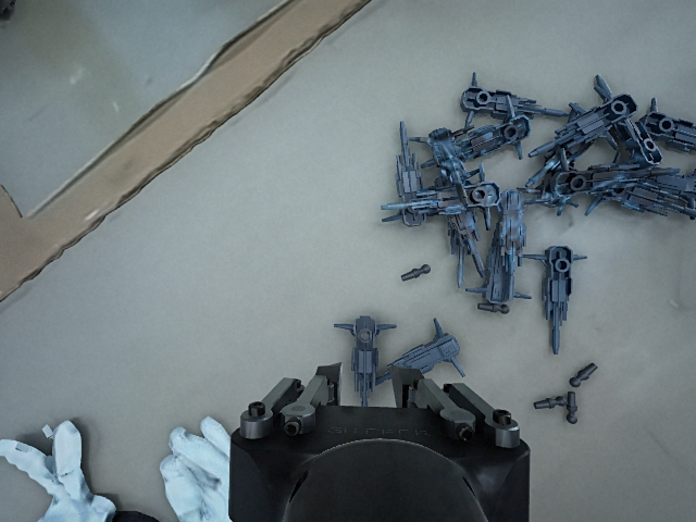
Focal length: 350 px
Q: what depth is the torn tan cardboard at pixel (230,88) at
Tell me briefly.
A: It's roughly 27.1 cm from the lens.
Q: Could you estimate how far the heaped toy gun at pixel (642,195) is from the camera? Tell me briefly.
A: The camera is 24.5 cm from the heaped toy gun at pixel (642,195).
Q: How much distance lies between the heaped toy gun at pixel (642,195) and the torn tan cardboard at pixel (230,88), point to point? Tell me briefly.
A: They're about 31.1 cm apart.
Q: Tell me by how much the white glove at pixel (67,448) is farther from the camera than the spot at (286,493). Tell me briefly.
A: About 16.9 cm.
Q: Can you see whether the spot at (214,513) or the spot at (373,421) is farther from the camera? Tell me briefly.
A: It's the spot at (214,513).
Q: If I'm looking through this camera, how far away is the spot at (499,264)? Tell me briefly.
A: That's 25.4 cm.
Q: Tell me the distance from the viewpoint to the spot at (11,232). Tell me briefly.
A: Around 27.5 cm.
